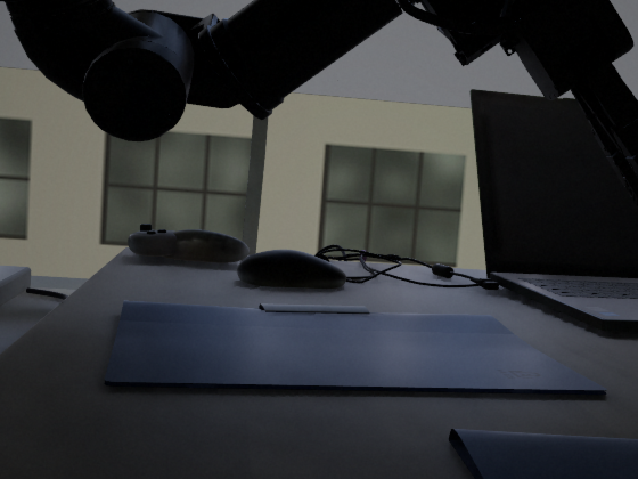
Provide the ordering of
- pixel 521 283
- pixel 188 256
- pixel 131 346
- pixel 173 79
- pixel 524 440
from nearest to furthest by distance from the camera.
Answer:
pixel 524 440 → pixel 131 346 → pixel 173 79 → pixel 521 283 → pixel 188 256

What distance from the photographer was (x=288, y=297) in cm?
83.7

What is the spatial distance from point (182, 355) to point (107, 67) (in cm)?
22.3

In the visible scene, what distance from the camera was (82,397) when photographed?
47.3 centimetres

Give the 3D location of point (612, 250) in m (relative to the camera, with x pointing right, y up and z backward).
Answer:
(0.359, -0.013, -1.048)

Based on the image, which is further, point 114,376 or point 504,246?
point 504,246

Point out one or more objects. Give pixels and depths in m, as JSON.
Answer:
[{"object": "gray game controller", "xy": [147, 238], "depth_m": 1.001}, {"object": "black cable", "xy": [442, 272], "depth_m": 1.044}, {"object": "computer mouse", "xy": [310, 268], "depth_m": 0.893}, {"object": "blue folder", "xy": [337, 362], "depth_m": 0.573}]

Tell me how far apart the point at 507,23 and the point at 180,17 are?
31.5 cm

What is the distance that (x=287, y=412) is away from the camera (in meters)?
0.47

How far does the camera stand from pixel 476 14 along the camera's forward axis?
635 millimetres

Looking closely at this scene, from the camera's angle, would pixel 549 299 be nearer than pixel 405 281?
Yes

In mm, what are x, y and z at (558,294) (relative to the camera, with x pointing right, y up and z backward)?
(241, -56, -865)

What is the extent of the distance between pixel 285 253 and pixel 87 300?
22.6 centimetres

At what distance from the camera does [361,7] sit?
64.9 centimetres

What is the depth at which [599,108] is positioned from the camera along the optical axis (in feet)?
1.79

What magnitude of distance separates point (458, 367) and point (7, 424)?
0.947ft

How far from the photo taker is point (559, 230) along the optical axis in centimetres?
104.0

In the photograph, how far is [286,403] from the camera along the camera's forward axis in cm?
48.7
